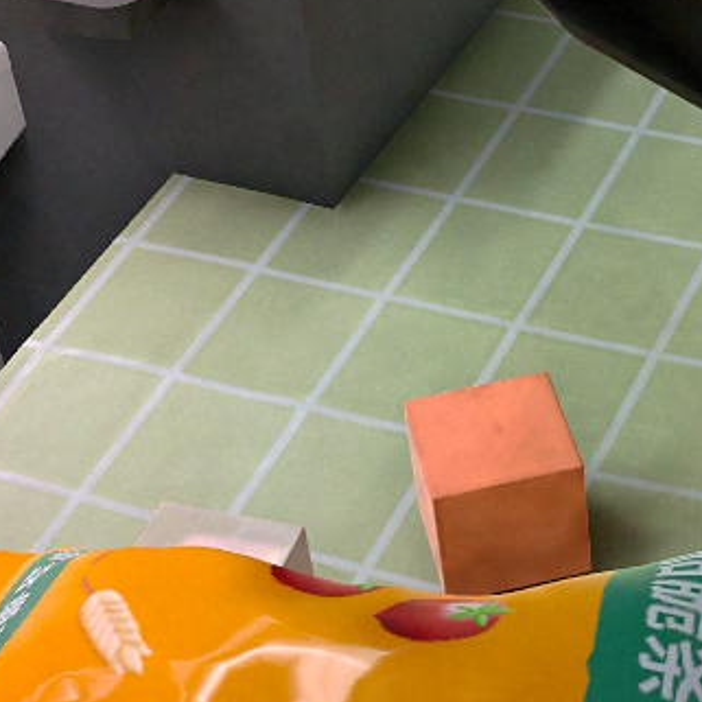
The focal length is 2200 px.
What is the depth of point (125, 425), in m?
0.57
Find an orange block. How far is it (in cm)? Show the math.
Location: (530, 501)
Edge pixels: (479, 385), (522, 585)
Span in pixels = sqrt((522 - 479)^2 + (585 - 385)^2) = 205 px
True span ≈ 4.8 cm
Distance from the camera = focal length * true span / span in pixels = 2200 * 4.8 / 205 = 51.5 cm
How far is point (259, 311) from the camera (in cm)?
59.9
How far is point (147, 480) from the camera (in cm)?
55.2
